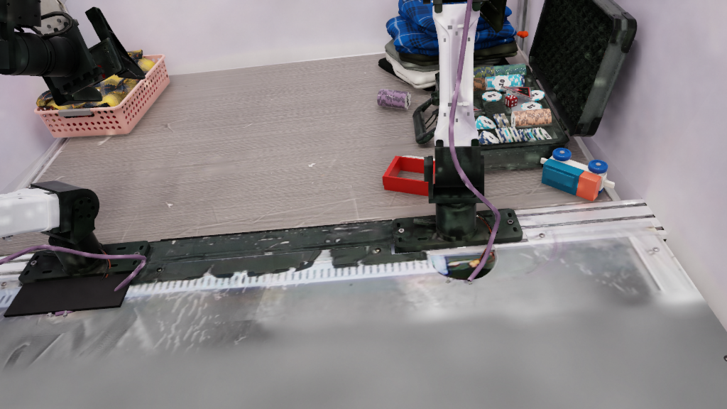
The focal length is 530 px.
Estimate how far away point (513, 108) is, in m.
1.05
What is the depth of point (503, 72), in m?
1.15
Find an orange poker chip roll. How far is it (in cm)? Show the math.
Location: (534, 115)
Opposite edges: (511, 119), (551, 115)
Span in pixels = √((551 − 511)² + (119 − 115)²) = 40 px
Physical span ≈ 7.3 cm
Depth = focal length × physical span / span in pixels = 530 × 7.3 / 40 = 96.7 cm
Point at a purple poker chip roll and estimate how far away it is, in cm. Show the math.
Location: (391, 101)
Opposite edges: (377, 96), (410, 101)
Span in pixels = √((410 − 377)² + (101 − 96)²) = 33 px
Physical span ≈ 7.7 cm
Depth = focal length × physical span / span in pixels = 530 × 7.7 / 33 = 123.7 cm
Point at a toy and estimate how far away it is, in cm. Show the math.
Location: (576, 174)
Opposite edges: (540, 161), (614, 186)
Span in pixels = √((614 − 540)² + (186 − 161)²) = 78 px
Physical span ≈ 12.9 cm
Depth = focal length × physical span / span in pixels = 530 × 12.9 / 78 = 87.7 cm
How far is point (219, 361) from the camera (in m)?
0.70
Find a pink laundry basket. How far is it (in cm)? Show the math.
Location: (113, 128)
Opposite edges: (52, 135), (168, 77)
Span in pixels = √((168 − 52)² + (135 − 77)²) = 130 px
Physical span ≈ 32.2 cm
Depth = focal length × physical span / span in pixels = 530 × 32.2 / 130 = 131.3 cm
